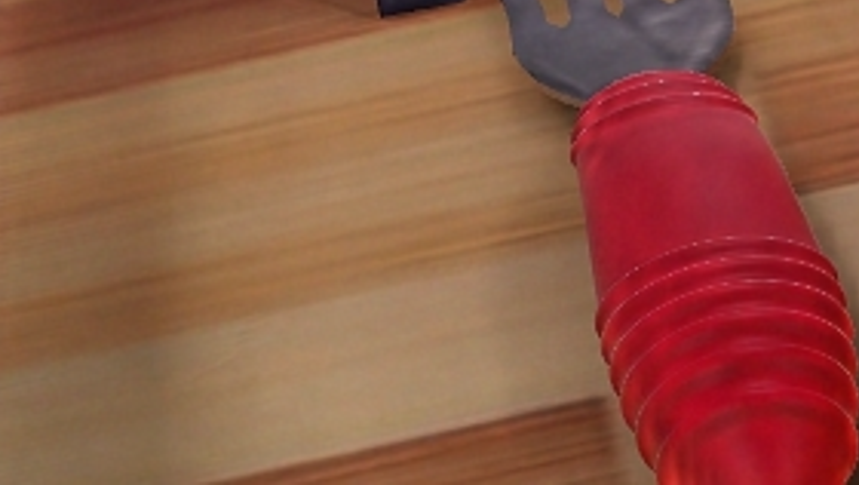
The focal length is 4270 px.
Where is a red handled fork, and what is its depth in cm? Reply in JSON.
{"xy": [707, 385], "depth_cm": 39.7}
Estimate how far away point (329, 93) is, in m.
0.496
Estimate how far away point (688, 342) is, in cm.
40.1
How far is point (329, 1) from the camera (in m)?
0.518
